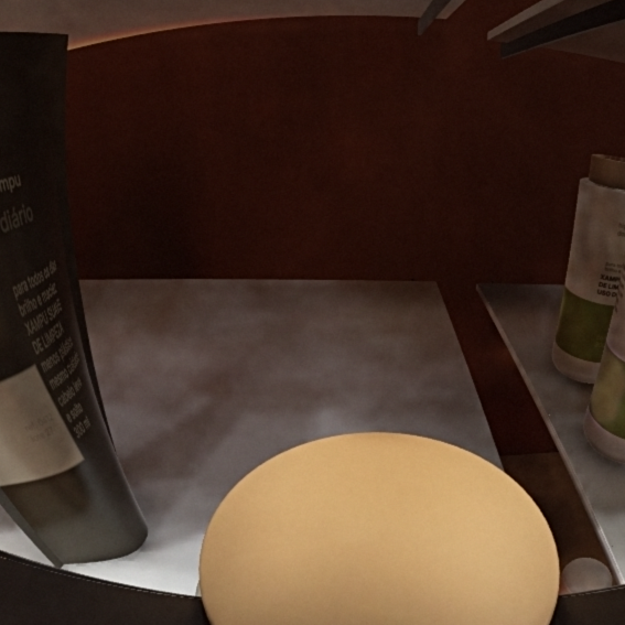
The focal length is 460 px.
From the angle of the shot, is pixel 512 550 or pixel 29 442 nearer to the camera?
pixel 512 550

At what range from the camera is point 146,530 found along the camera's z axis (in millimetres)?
199

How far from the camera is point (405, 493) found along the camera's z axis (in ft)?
0.327

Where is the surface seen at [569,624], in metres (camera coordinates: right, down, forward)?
(0.045, 0.058, 0.062)

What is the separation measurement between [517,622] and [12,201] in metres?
0.188

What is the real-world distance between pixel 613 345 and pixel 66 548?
29.5 centimetres

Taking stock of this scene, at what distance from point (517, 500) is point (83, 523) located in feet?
0.571

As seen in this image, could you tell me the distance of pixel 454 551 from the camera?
0.083 metres

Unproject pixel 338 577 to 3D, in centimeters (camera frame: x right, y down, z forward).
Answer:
(0.4, 5.2, 8.1)

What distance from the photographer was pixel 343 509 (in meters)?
0.097

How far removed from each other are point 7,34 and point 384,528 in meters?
0.200

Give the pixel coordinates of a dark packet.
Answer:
(1, 394)

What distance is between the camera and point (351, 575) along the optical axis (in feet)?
0.264

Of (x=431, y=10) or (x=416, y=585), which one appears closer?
(x=416, y=585)

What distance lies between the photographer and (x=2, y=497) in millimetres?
151

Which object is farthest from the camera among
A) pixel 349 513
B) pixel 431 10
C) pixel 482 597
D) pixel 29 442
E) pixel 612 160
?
pixel 431 10

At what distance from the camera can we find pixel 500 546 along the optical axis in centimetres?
8.2

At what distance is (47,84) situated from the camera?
153 millimetres
